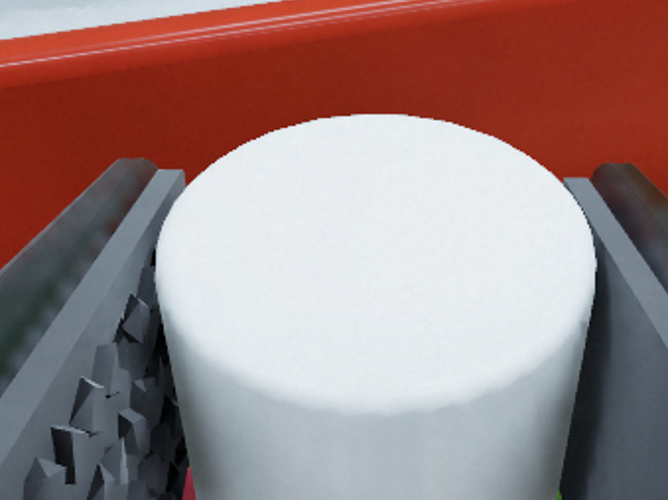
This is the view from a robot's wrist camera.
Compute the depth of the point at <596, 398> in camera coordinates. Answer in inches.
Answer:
2.8 in
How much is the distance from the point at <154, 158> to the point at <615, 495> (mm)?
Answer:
85 mm
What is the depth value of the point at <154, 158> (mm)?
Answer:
134 mm
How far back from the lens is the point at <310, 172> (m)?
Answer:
0.075 m
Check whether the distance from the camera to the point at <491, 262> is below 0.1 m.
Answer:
yes
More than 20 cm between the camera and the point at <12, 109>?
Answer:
no
